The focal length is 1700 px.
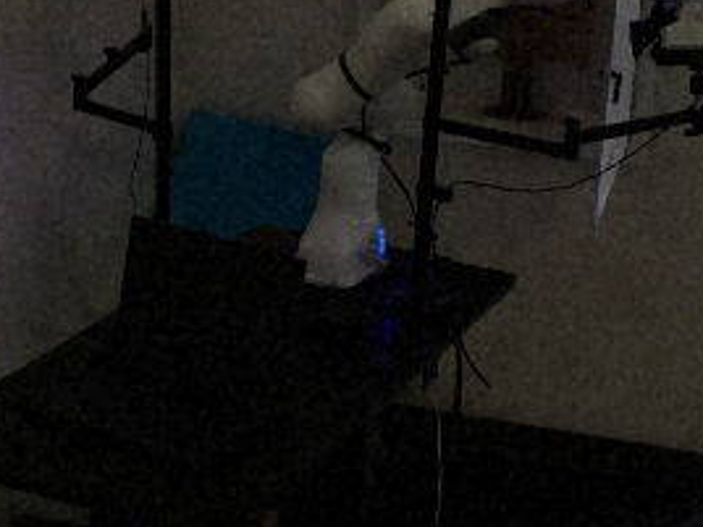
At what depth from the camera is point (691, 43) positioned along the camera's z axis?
323.0cm

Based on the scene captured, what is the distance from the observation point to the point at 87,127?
397.8 centimetres

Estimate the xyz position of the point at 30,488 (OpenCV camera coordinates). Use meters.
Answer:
(-0.481, 0.339, 2.578)

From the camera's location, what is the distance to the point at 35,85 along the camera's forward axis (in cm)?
370.7

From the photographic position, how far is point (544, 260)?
429.4 cm

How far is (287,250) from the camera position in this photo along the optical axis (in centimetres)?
354.0

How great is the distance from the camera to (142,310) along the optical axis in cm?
294.3

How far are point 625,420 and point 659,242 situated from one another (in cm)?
50.0

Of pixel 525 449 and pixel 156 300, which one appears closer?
pixel 156 300

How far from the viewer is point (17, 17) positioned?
359.1 centimetres

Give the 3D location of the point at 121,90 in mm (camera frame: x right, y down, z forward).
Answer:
(-548, -414, 4127)

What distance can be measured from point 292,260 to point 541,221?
1.589 meters

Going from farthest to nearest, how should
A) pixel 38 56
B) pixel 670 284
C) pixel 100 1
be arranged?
pixel 670 284, pixel 100 1, pixel 38 56

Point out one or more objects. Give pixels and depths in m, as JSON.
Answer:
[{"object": "laptop", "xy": [242, 302], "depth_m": 2.837}, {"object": "robot desk", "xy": [344, 405], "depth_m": 2.858}]

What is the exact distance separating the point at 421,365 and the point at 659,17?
85.4 centimetres

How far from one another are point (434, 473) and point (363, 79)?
60.74 inches

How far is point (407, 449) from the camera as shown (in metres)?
4.524

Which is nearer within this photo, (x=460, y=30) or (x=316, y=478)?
(x=460, y=30)
